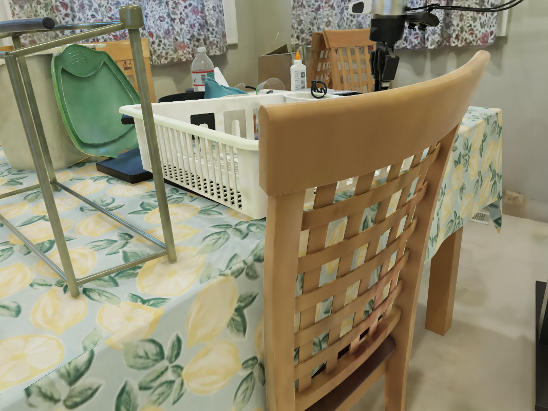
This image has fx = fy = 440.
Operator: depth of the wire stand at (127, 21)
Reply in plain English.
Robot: Looks like 42.4 centimeters.
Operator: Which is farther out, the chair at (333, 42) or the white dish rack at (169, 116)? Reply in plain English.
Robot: The chair is further away.
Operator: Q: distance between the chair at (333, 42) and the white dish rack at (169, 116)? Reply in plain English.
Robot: It comes to 158.6 centimeters.
